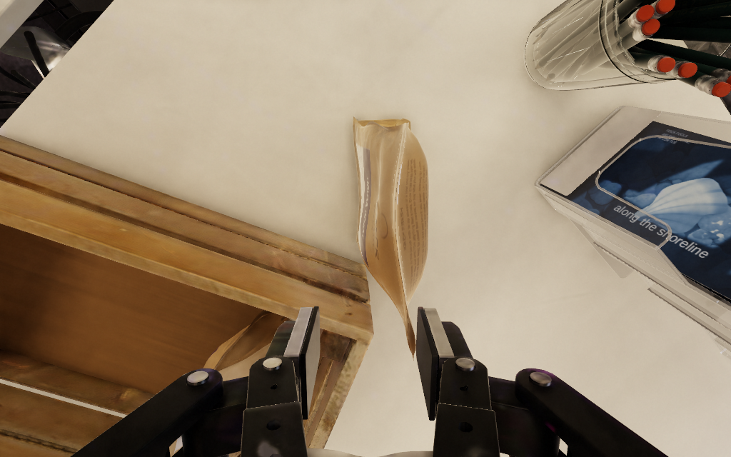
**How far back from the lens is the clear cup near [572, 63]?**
28.2 cm.

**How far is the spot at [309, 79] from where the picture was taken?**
36.1 cm.

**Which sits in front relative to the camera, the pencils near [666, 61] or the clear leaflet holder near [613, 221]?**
The pencils.

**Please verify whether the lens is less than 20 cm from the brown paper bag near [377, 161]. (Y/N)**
N.

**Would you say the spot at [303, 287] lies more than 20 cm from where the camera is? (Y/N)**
Y.

